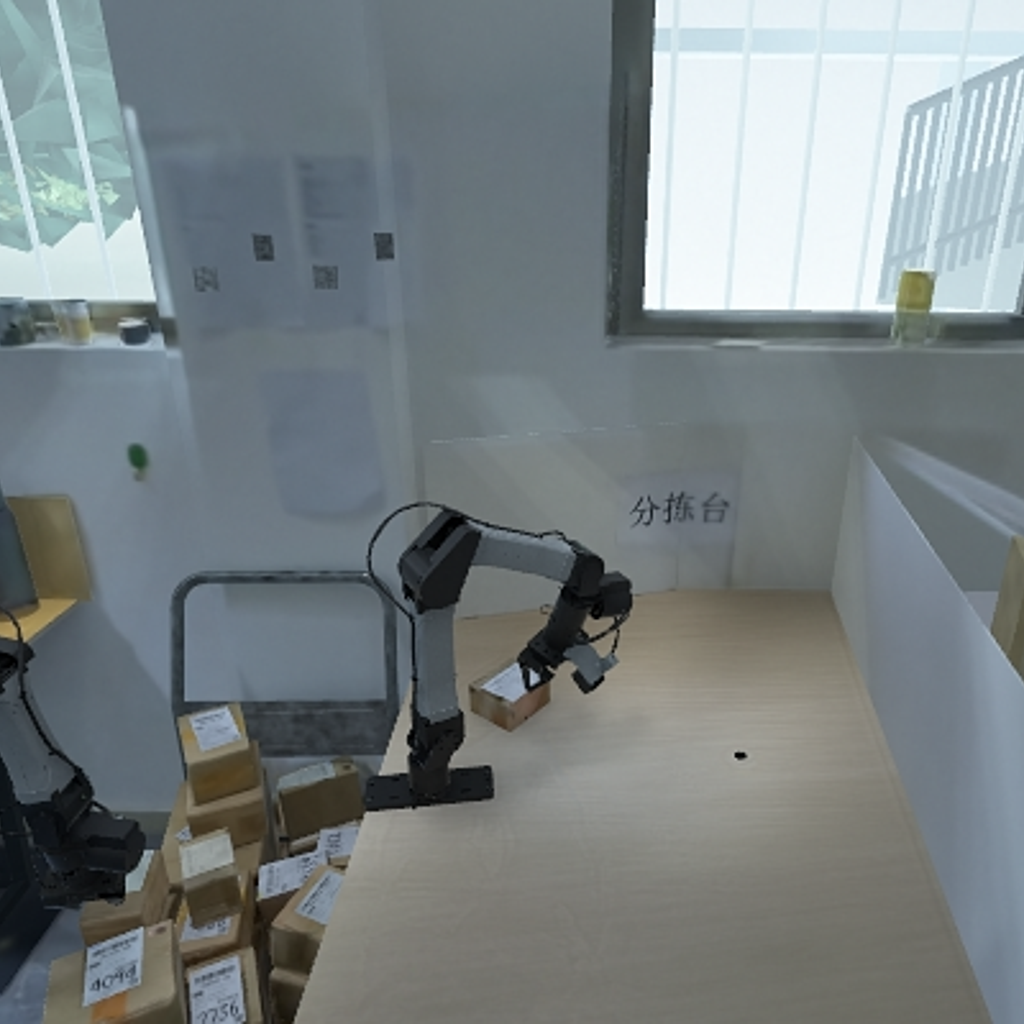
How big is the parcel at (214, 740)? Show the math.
Actual size ≈ 18.3 cm
Endpoints: (207, 709), (227, 796)
Apparent size = √((227 − 207)² + (796 − 709)²) = 89 px
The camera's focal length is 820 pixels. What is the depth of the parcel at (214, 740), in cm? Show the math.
Distance = focal length × actual size ÷ apparent size = 820 × 18.3 ÷ 89 = 168.6 cm
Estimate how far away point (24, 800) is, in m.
1.12
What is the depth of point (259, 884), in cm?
152.7
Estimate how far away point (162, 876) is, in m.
1.46
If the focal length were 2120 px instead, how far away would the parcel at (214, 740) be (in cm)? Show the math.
Distance = focal length × actual size ÷ apparent size = 2120 × 18.3 ÷ 89 = 435.9 cm
